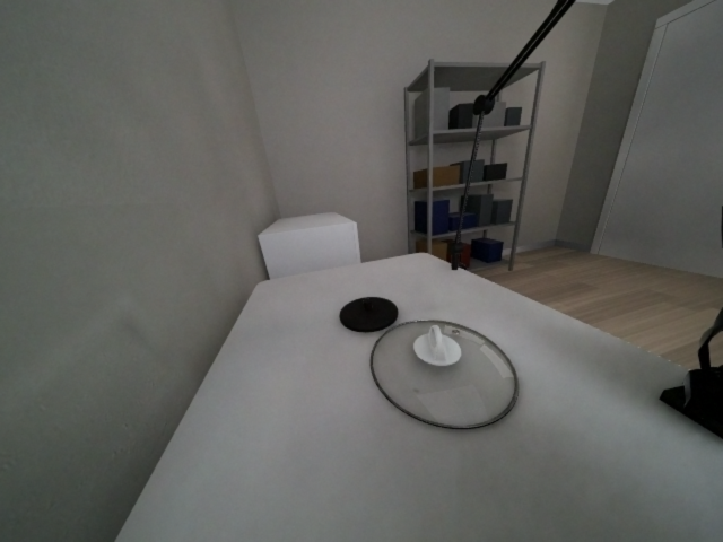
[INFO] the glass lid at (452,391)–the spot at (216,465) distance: 26.0 cm
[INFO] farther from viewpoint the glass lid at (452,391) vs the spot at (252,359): the spot at (252,359)
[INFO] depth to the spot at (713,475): 16.8 cm
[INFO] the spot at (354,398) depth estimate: 26.4 cm
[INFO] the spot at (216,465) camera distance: 21.1 cm
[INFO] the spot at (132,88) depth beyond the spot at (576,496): 18.5 cm
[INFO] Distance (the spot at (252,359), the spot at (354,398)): 19.3 cm
